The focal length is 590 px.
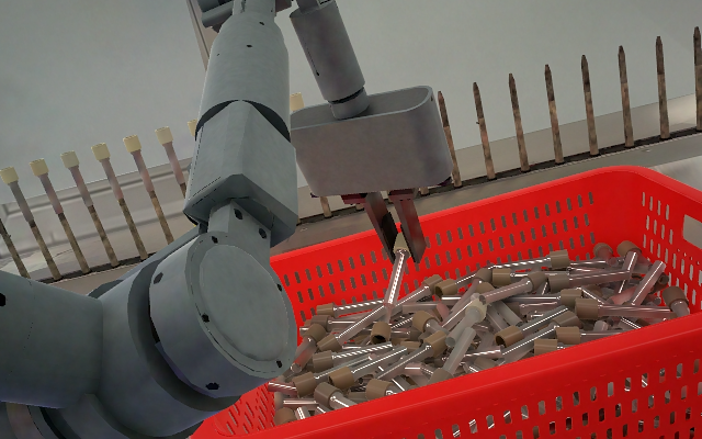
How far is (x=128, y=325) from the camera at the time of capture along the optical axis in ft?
0.73

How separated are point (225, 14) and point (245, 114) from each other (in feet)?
0.69

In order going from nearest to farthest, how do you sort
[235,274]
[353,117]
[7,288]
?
[7,288], [235,274], [353,117]

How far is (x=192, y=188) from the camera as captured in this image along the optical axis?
0.28 meters

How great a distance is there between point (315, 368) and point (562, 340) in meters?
0.25

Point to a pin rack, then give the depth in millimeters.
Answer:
[661, 76], 826 millimeters

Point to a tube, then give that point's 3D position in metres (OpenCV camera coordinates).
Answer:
(391, 296), at (0.041, 0.079, 0.604)

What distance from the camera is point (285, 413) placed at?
57.6 centimetres

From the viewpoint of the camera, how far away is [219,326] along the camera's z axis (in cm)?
21.7

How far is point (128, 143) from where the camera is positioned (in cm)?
87.2

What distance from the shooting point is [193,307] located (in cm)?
21.2

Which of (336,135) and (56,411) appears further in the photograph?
(336,135)

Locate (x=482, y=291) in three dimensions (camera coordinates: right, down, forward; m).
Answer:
(0.151, 0.083, 0.678)

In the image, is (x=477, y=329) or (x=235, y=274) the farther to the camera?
(x=477, y=329)

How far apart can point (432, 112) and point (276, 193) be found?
10.95 inches

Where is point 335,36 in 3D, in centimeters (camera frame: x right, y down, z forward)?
(-1.4, -15.6, 50.4)

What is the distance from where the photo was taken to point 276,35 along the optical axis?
1.281 ft

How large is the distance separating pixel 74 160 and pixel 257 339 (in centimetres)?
77.3

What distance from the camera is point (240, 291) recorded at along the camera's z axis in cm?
23.4
